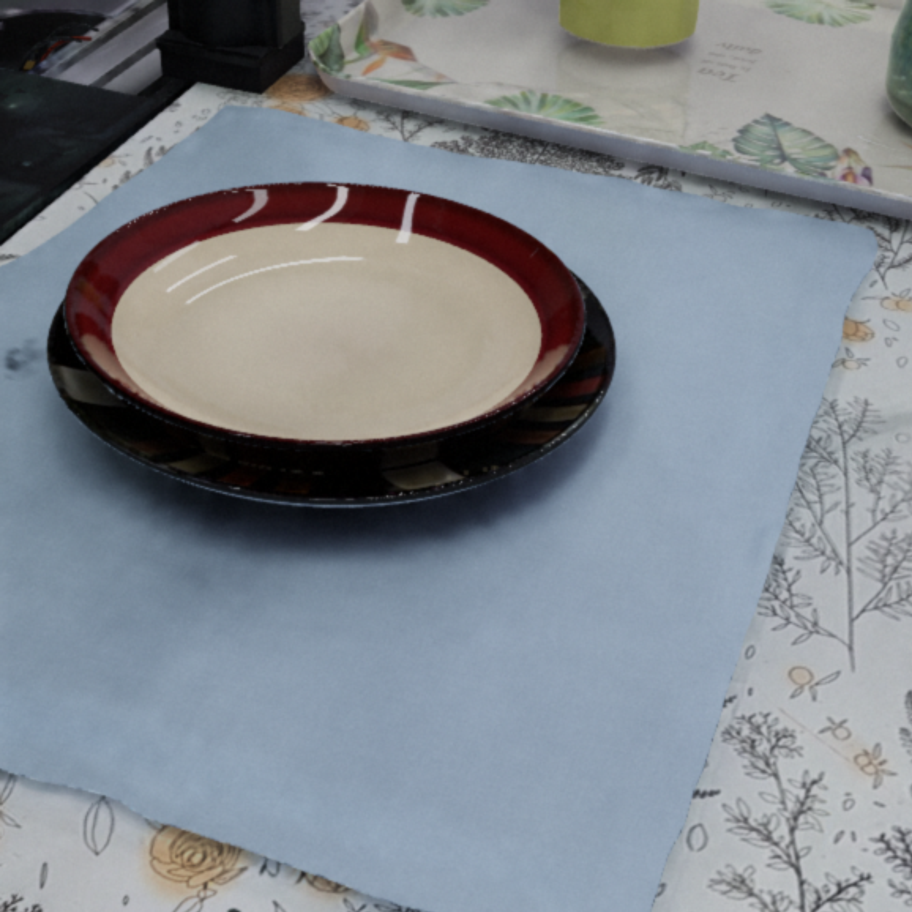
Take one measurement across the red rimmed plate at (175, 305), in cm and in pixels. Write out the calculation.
Physical size ≈ 20.1 cm
Edge pixels: (65, 326), (585, 326)
Size in pixels = 585 - 65 = 520 px
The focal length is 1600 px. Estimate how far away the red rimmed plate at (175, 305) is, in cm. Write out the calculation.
Distance = focal length · physical size / size in pixels = 1600 · 20.1 / 520 = 61.8 cm
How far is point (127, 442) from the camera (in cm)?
57.8
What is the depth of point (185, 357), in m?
0.636
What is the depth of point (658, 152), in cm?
82.9
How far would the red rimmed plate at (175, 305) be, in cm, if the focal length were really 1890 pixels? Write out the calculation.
Distance = focal length · physical size / size in pixels = 1890 · 20.1 / 520 = 73.1 cm
